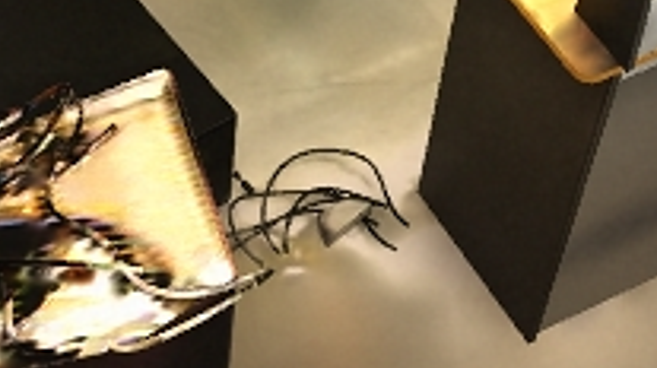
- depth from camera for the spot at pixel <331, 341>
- About 2.52m.
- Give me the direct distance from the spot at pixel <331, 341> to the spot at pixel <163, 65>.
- About 0.42m.
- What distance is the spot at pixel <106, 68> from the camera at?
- About 2.50m.
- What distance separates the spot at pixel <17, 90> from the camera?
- About 2.47m.
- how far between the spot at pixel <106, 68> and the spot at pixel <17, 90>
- About 0.12m.
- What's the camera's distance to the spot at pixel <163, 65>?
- About 2.51m.
